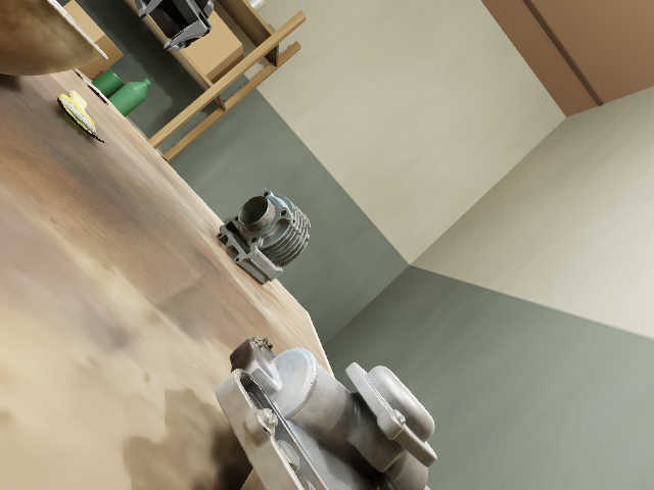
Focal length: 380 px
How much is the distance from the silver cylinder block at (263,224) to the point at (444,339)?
approx. 116.6 centimeters
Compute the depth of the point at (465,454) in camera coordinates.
approx. 101.1 centimeters
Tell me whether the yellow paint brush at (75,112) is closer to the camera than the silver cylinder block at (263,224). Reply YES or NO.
YES
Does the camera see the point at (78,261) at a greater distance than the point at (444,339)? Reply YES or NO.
NO
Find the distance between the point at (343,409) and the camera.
approx. 16.0 centimeters
